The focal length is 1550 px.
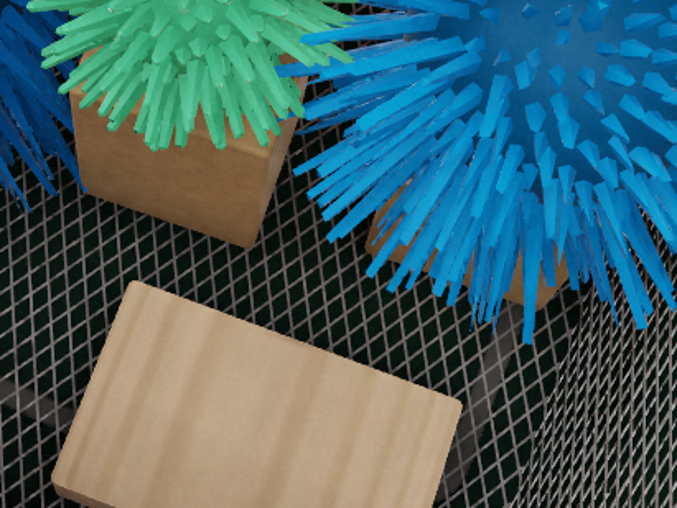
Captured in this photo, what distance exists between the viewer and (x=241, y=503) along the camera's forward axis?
0.752 feet

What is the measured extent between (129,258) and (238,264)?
18 millimetres

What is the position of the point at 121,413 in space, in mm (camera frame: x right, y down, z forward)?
(-32, 24, 231)

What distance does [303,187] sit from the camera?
0.26 m

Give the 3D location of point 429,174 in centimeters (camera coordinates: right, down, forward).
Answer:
(1.1, -1.0, 19.8)

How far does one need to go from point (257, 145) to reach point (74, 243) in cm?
5.2

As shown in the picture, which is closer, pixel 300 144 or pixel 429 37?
pixel 429 37

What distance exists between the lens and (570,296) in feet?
0.86

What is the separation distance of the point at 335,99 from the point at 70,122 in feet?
0.17

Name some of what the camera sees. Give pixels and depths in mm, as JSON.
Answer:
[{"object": "wooden block", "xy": [315, 482], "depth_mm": 232}]

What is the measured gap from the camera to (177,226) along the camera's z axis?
25.7 cm

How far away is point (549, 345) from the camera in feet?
0.85

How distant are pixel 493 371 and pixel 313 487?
0.04 meters

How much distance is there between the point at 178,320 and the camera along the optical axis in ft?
0.78

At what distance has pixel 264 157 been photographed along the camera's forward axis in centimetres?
21.3

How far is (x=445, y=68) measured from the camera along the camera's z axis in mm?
182

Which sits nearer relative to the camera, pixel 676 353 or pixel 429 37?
pixel 429 37
